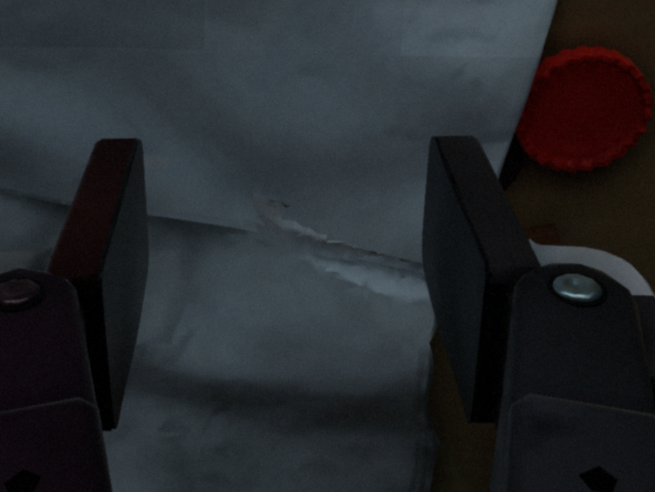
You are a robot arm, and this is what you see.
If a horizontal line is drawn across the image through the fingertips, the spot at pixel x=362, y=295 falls below it.
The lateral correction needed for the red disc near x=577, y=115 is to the right.
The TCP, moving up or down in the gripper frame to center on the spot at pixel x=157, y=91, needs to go 1.5 cm down.
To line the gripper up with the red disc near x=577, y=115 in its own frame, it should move 7.3 cm right and 2.4 cm down.
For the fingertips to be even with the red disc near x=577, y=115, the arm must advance 8.5 cm.
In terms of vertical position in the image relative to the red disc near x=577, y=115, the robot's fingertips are further down.
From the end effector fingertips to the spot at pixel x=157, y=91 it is 8.6 cm.
